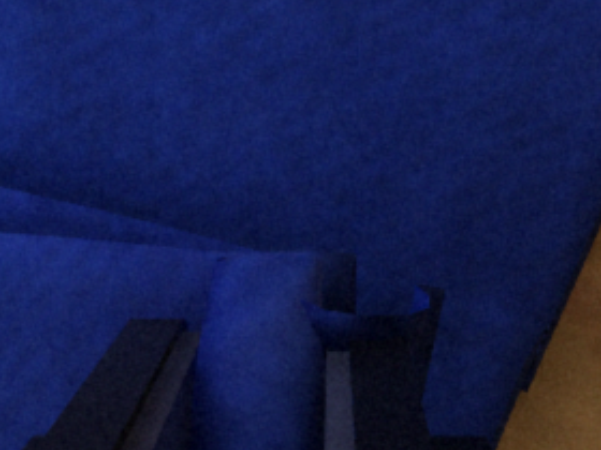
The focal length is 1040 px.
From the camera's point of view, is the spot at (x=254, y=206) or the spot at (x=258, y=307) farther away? The spot at (x=254, y=206), it's more distant.
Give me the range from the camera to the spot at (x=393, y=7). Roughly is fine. 13 cm.
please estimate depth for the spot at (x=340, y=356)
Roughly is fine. Depth: 9 cm.
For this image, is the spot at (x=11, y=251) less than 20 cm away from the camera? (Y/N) Y
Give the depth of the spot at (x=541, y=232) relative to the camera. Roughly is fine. Estimated at 13 cm.
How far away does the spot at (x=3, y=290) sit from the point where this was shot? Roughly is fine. That's 12 cm.
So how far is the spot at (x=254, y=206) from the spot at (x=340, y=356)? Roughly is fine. Just about 5 cm.
